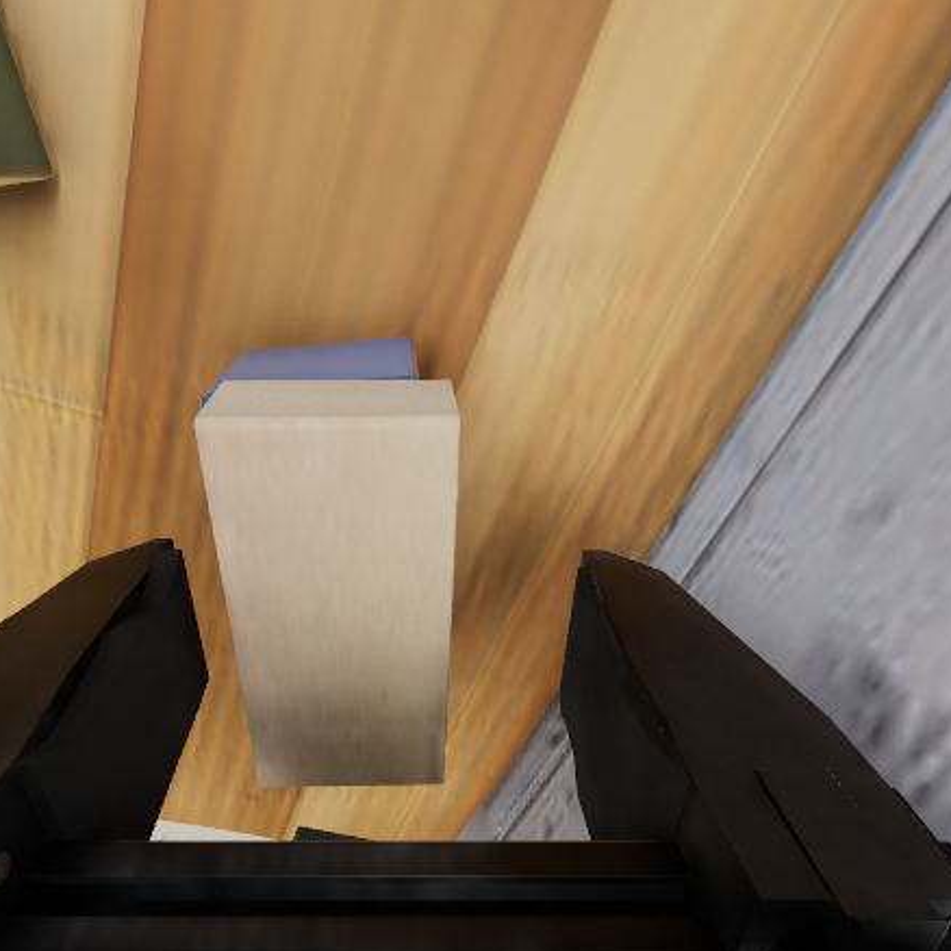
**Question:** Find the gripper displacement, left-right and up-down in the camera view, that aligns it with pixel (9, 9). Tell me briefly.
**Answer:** About 5 centimeters to the left and 7 centimeters up.

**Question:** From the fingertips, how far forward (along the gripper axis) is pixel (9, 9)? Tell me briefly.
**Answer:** Approximately 4 centimeters.

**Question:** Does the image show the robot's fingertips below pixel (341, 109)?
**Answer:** Yes.

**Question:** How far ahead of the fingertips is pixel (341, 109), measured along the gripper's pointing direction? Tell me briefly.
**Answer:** About 4 centimeters, forward only.

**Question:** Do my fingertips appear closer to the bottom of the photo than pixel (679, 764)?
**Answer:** No.

